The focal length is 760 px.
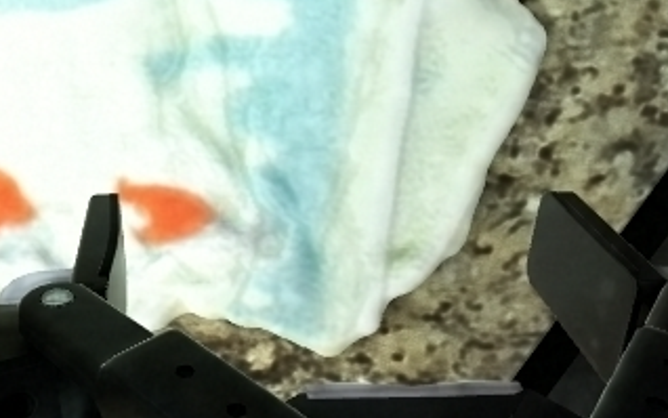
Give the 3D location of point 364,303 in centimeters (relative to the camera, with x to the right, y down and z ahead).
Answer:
(1.1, 3.7, 30.3)

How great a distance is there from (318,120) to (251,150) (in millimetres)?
26

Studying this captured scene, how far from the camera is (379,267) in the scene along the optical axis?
0.985ft

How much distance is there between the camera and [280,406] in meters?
0.088

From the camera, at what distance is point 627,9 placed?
0.289 meters

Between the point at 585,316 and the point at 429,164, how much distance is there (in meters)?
0.143

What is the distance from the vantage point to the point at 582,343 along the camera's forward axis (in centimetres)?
15.4

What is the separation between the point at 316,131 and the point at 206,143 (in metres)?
0.041

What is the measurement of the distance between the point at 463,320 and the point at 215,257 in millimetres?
122

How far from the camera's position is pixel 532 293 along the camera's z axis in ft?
1.112

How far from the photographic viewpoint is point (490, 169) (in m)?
0.307

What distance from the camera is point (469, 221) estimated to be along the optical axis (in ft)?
1.001

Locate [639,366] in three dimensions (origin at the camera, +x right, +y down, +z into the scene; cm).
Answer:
(3.7, 1.9, 10.2)

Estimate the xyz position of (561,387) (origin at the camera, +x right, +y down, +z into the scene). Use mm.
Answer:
(93, 74, 340)

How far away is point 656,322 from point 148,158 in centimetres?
17.1

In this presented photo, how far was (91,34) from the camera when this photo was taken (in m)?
0.222

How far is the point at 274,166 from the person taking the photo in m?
0.271
